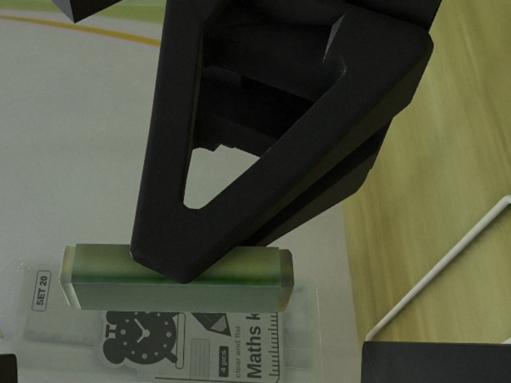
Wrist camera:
What's the approach distance from the fingertips to pixel (478,61) (cm)? Digits only.

22.4

Hey, is the hand aimed at pixel (409,77) to within about 5.1 centimetres? (yes/no)

No.

Which way must you shift to be aligned with pixel (478,61): left or right?

right

How far do I need to slide sideways to line up with pixel (439,51) (cm)?

16.3 to the right

If the gripper moves 50 centimetres in the direction it points, is it still short of pixel (439,51), or not? (yes/no)

No.

Up or down, in the image from the gripper's camera, to point the fingers at pixel (478,61)?

up

